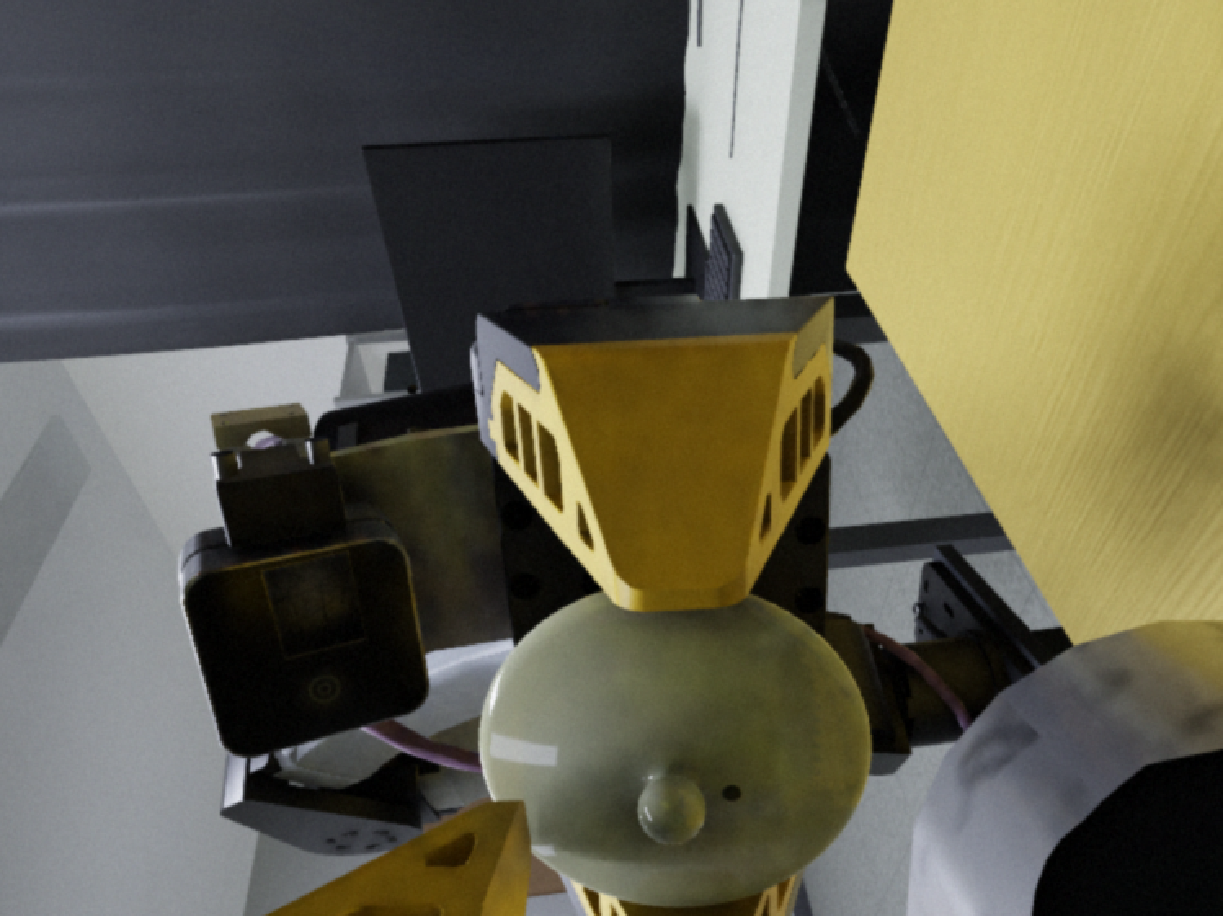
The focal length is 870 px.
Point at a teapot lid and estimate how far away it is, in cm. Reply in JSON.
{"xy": [691, 810], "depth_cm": 10.5}
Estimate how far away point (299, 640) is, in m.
0.181
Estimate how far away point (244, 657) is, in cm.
16.5
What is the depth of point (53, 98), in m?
1.107
